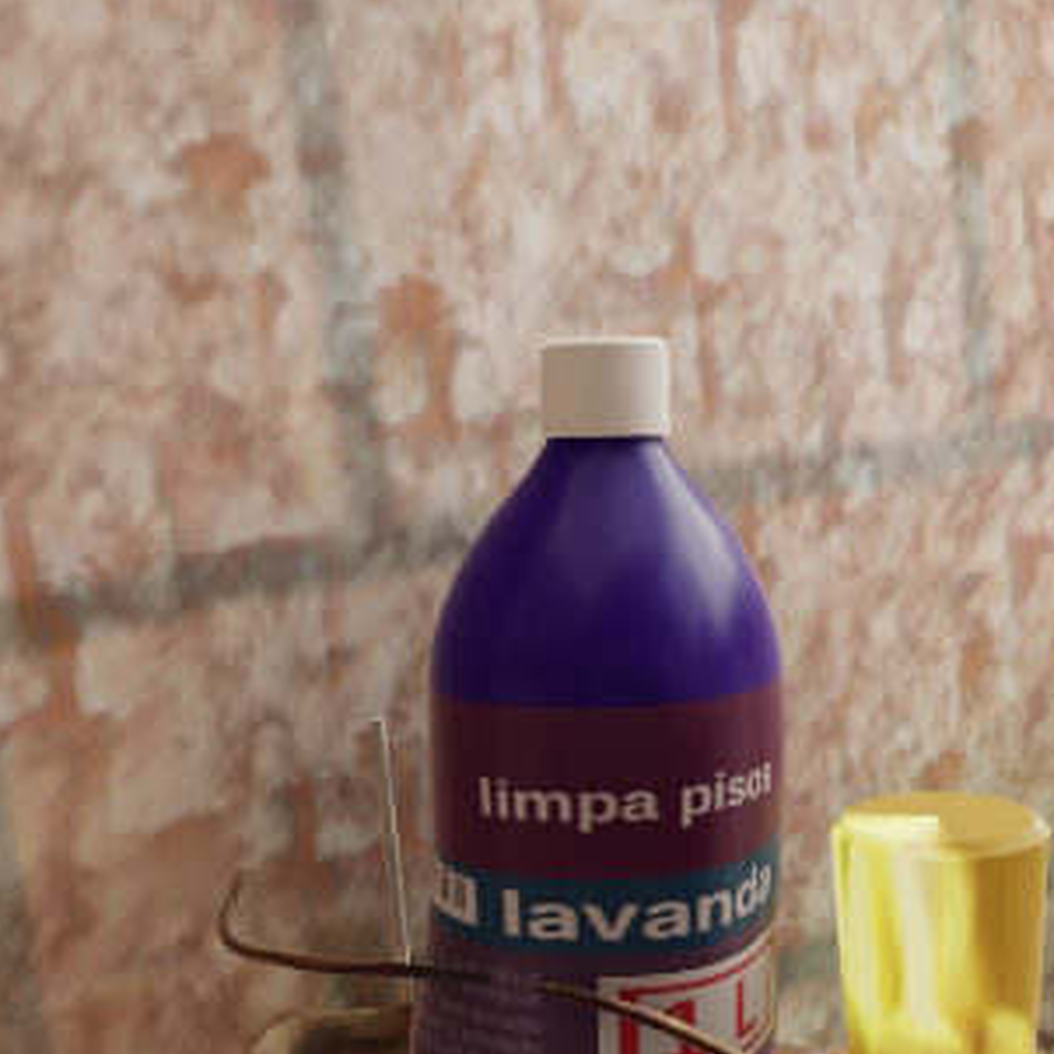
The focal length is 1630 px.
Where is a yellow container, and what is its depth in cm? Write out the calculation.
Pixel: (919, 943)
Endpoints: (840, 971), (1039, 971)
Size in pixels = 1039 − 840 = 199 px
True size ≈ 5.6 cm
Depth = focal length × true size ÷ size in pixels = 1630 × 5.6 ÷ 199 = 45.9 cm
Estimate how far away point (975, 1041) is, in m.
0.46
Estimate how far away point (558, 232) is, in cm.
57.7
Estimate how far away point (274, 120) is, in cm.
52.2
